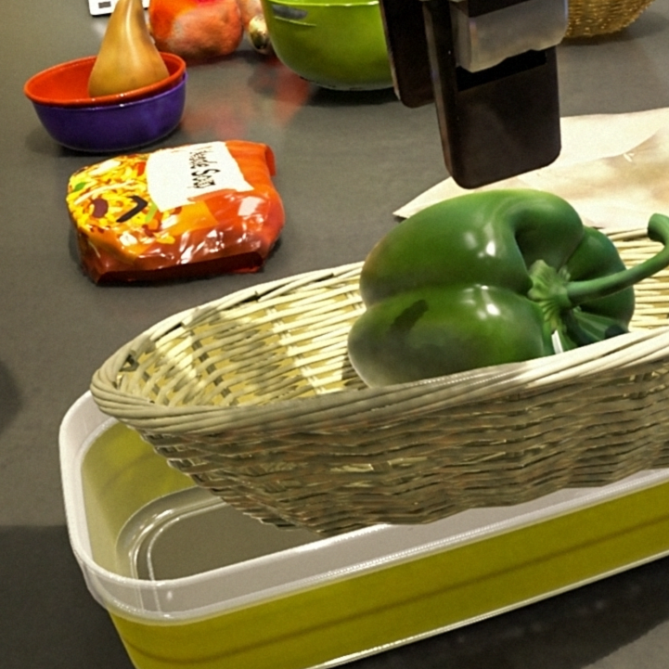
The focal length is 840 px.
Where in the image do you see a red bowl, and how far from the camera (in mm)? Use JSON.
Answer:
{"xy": [59, 86], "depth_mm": 763}

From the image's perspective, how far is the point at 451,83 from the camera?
15.5 centimetres

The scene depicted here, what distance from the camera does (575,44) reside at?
86.1 cm

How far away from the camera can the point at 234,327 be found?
1.015 ft

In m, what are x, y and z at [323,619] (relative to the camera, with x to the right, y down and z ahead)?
(-0.003, 0.088, 0.254)

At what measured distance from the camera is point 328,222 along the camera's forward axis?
56.5 cm

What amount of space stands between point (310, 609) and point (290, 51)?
59.4 centimetres

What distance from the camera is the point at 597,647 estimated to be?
278 millimetres

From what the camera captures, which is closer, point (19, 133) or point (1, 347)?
point (1, 347)

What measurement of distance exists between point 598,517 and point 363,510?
0.091 meters

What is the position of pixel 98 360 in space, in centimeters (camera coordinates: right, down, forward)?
(-12.6, 1.4, 44.4)

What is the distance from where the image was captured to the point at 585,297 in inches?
9.89

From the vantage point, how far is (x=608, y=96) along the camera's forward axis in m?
0.726

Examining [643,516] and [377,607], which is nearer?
[377,607]

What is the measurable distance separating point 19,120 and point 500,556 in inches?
27.86

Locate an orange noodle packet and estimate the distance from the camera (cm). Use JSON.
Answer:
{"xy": [217, 181], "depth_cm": 53.8}

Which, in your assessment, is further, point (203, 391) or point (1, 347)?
point (1, 347)

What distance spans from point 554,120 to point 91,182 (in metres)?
0.447

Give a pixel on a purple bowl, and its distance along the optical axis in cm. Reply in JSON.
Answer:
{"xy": [94, 123], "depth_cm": 67.9}

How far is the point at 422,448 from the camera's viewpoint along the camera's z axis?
198mm
